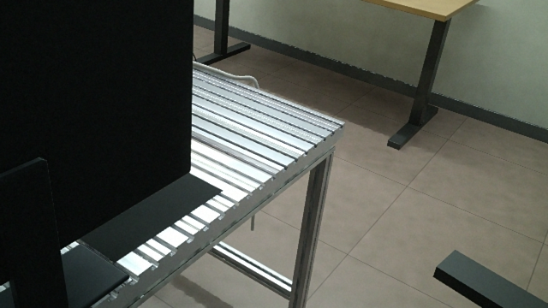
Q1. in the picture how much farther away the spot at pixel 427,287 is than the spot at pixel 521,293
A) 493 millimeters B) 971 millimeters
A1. B) 971 millimeters

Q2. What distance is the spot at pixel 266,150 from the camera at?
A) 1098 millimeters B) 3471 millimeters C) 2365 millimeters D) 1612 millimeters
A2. A) 1098 millimeters

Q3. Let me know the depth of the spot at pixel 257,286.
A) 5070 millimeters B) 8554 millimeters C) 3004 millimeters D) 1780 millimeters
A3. D) 1780 millimeters

